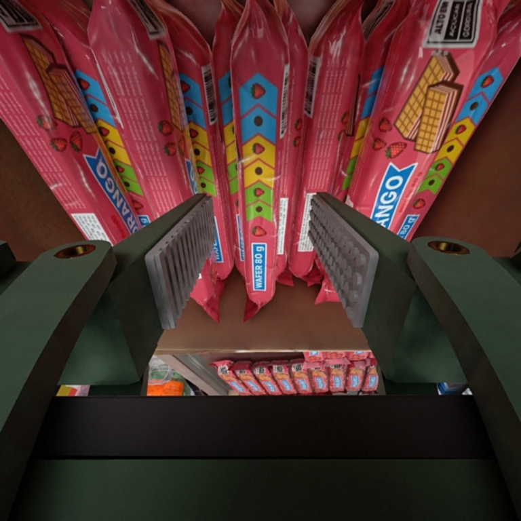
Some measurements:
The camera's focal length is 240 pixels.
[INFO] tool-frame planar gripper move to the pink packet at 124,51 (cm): 5.6 left / 6.6 up
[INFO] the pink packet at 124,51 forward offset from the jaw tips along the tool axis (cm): 1.0
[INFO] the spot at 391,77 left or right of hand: right
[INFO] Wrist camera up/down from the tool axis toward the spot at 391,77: up
